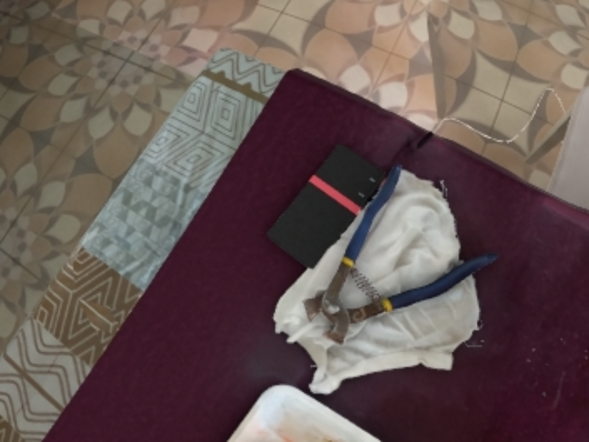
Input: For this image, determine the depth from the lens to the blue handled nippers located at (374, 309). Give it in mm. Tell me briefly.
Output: Looks like 555 mm.
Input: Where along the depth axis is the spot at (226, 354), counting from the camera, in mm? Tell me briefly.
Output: Close to 575 mm.
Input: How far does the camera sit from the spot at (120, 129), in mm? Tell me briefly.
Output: I'd estimate 1595 mm.
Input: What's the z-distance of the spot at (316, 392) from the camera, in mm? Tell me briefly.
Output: Roughly 547 mm.
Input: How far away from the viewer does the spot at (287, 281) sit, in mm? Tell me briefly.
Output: The spot at (287, 281) sits about 595 mm away.
